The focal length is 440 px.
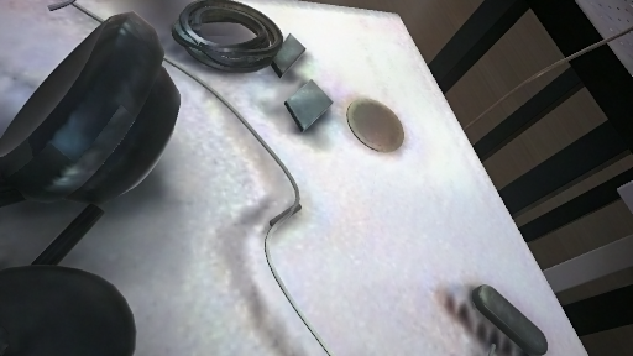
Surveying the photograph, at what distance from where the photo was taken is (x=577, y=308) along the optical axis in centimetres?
124.6

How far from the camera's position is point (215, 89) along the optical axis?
0.348m

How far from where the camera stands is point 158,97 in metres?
0.230

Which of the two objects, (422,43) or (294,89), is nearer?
(294,89)

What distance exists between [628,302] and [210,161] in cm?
123.9

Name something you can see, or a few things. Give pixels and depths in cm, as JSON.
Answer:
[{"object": "flat square block", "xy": [308, 98], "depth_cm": 37.6}, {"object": "flat rectangular block", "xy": [291, 46], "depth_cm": 39.6}, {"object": "dark grey rounded bar", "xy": [488, 299], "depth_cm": 34.0}]

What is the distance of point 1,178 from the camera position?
207 millimetres

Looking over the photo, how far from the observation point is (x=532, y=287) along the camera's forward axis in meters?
0.383

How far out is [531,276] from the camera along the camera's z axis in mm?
390

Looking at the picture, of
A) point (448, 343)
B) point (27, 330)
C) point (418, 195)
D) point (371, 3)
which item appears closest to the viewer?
point (27, 330)

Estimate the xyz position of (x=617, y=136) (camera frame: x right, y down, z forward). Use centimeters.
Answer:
(42.4, -5.8, 62.6)

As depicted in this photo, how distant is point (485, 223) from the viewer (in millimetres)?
399

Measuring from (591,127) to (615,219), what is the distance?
19.86 inches

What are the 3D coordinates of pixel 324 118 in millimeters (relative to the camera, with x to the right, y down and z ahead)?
(7, -51, 382)

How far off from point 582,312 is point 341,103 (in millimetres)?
1186

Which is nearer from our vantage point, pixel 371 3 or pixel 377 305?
pixel 377 305

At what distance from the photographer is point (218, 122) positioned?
1.092 feet

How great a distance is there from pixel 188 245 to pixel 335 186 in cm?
12.4
